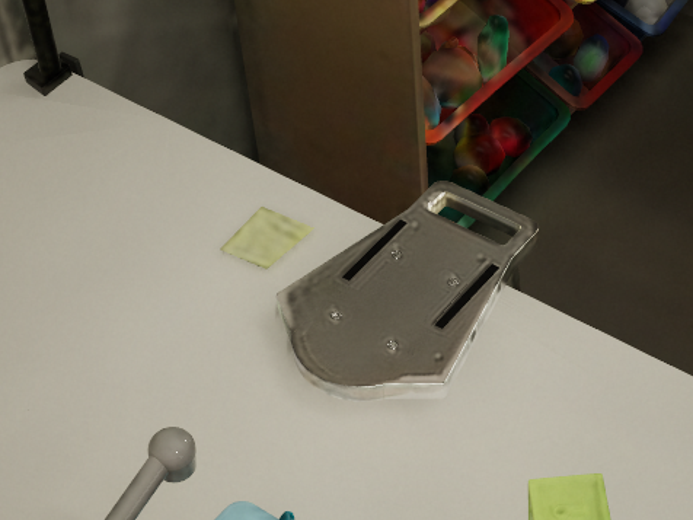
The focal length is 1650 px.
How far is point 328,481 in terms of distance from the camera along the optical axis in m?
1.465

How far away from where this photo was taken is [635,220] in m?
2.575

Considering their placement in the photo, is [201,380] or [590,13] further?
[590,13]

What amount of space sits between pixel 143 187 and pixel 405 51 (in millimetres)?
447

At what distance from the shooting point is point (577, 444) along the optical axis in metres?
1.470

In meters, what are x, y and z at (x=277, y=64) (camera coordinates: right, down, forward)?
(-0.093, -0.264, 2.233)

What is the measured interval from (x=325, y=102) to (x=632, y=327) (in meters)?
0.582

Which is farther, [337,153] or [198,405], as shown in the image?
[337,153]

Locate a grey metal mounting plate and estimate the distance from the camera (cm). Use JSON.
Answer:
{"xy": [376, 325], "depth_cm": 156.0}

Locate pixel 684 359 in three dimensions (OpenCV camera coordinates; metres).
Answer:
(0.486, 0.142, 2.374)

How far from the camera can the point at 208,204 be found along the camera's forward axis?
5.660ft

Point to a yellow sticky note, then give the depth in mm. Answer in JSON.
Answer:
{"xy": [268, 225], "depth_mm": 1693}

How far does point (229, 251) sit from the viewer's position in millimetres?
1671

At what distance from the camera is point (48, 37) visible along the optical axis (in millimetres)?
1837

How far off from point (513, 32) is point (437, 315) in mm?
938

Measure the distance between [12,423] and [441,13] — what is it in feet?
2.672

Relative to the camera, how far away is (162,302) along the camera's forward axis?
163.3 cm

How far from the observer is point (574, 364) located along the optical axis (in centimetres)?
153.5

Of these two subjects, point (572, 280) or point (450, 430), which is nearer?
point (450, 430)
